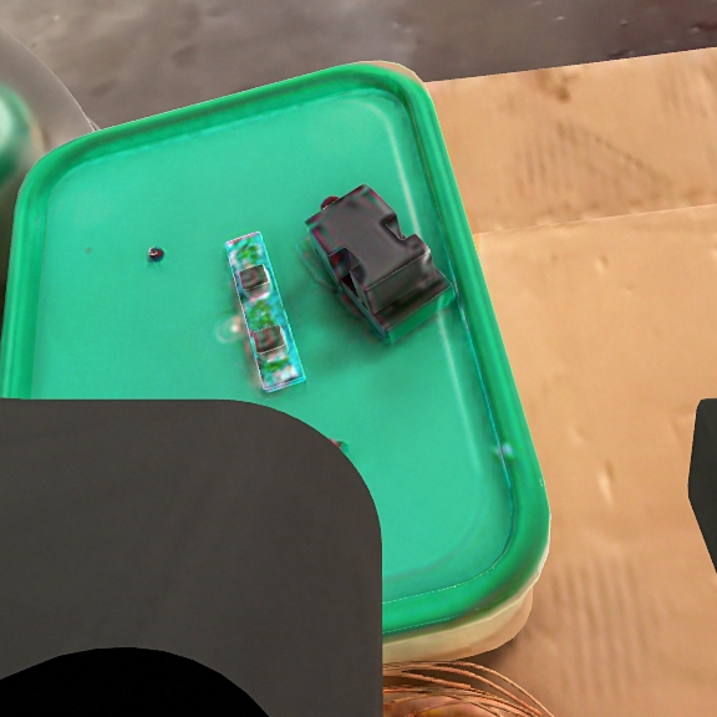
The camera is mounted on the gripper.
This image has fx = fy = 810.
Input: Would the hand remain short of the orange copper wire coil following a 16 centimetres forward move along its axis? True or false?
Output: False.
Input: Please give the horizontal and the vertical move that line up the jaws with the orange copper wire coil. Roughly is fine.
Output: 1 centimetre right, 11 centimetres down.
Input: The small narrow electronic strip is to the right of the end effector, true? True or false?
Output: False.
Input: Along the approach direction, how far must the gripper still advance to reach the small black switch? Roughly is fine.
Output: 12 centimetres.
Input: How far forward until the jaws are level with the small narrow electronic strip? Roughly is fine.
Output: 11 centimetres.
